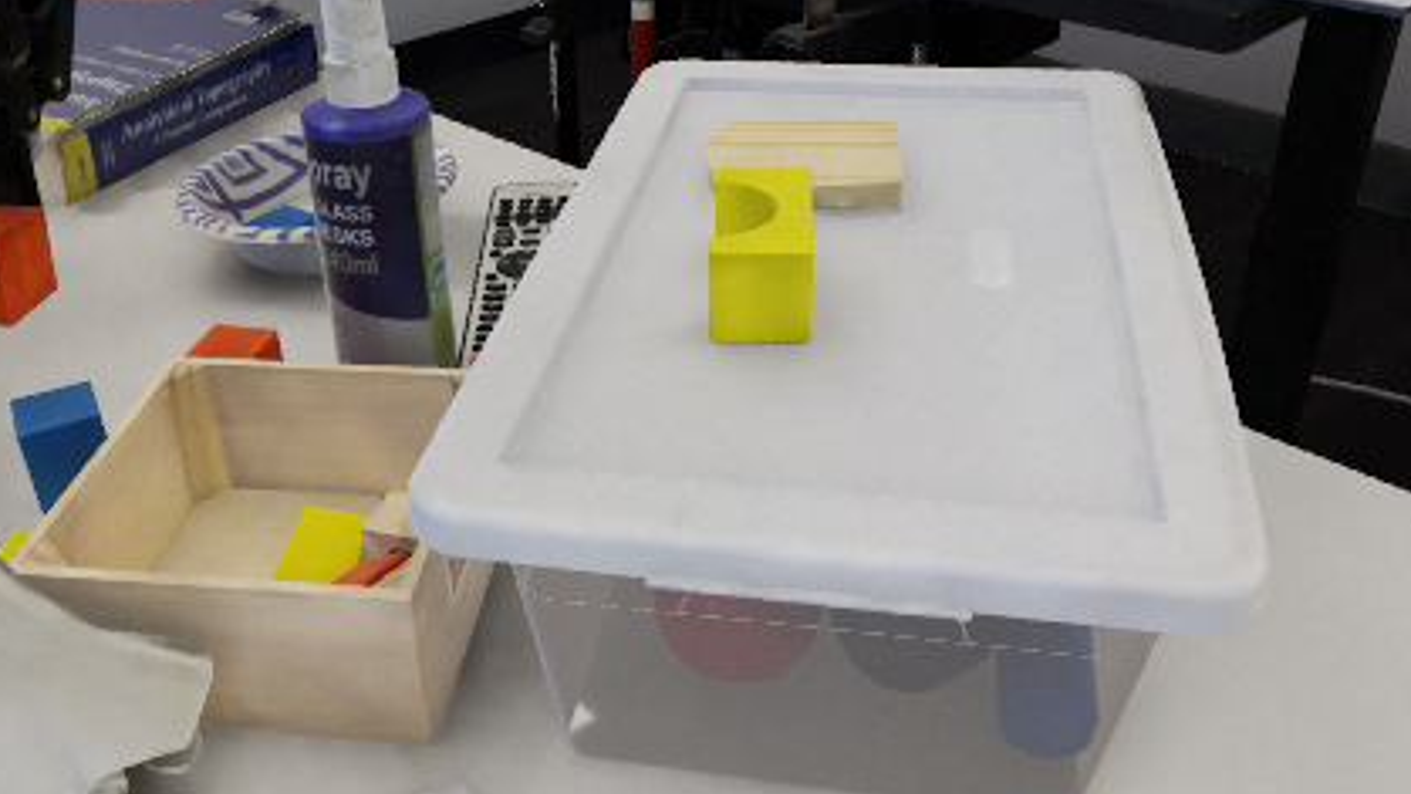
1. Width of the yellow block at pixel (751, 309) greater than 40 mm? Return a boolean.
false
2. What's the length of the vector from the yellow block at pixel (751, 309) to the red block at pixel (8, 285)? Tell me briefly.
Somewhere around 244 mm.
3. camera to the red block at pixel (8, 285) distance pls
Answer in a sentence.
It's roughly 456 mm from the lens.
